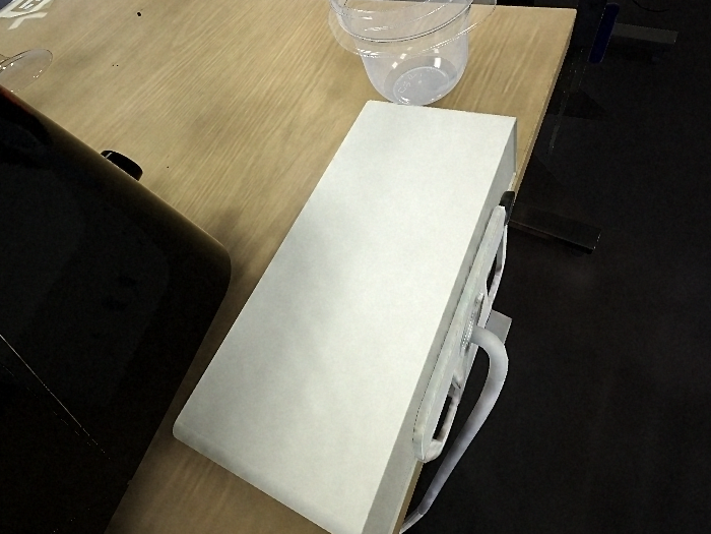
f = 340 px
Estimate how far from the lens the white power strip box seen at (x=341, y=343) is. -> 0.119 meters
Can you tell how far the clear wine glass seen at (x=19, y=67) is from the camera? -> 0.433 meters
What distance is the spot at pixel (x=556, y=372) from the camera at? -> 0.749 meters
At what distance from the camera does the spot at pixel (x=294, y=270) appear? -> 0.140 meters
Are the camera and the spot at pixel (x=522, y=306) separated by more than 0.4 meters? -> yes
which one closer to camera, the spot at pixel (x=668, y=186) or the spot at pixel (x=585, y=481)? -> the spot at pixel (x=585, y=481)
